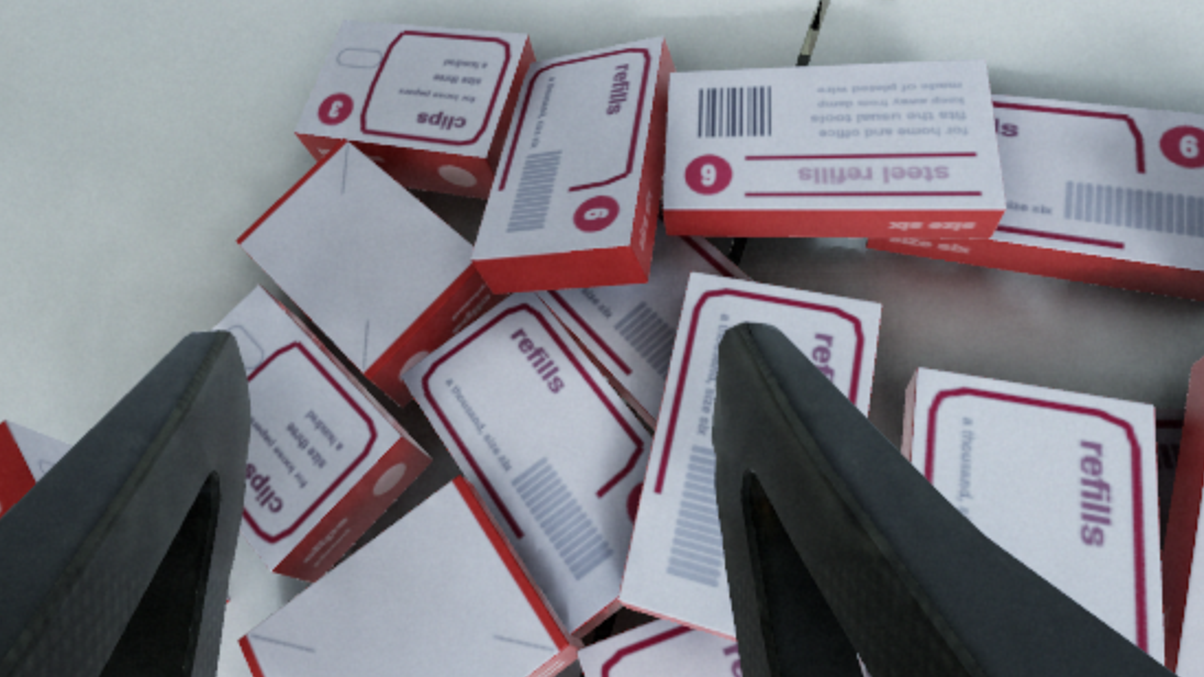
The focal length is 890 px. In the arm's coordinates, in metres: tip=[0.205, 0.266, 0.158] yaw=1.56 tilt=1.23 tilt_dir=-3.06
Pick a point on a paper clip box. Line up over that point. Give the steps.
Paper clip box: pixel (422, 587)
Going straight down, the gripper lands at: (594, 511)
Gap right in the image ≈ -0.033 m
Gap up in the image ≈ -0.014 m
Image right, in the arm's axes = (cos(yaw), sin(yaw)) = (cos(1.56), sin(1.56)) = (0.011, 1.000)
Image up, in the arm's axes = (-sin(yaw), cos(yaw)) = (-1.000, 0.011)
Move = gap right · image right + gap up · image up = -0.033 · (0.011, 1.000) + (-0.014) · (-1.000, 0.011) = (0.014, -0.033) m
Target = tip + move = (0.205, 0.266) + (0.014, -0.033) = (0.219, 0.233) m
Length of the move = √(0.014² + (-0.033)²) = 0.036 m
Lined up before the move (within 0.02 m)? 0.036 ≥ 0.02, so no
